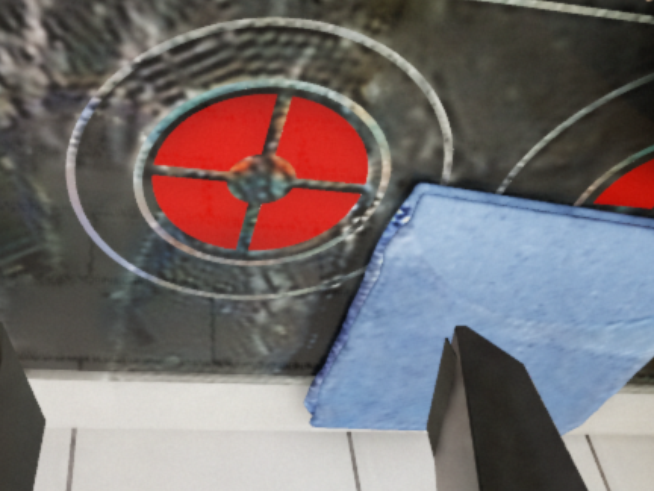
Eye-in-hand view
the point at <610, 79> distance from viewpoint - 0.178 m
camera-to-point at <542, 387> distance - 0.270 m
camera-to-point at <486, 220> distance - 0.201 m
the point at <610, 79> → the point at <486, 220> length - 0.045 m
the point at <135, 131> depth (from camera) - 0.170 m
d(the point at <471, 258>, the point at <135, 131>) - 0.095 m
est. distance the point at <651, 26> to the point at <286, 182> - 0.087 m
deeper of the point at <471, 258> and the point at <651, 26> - the point at <471, 258>
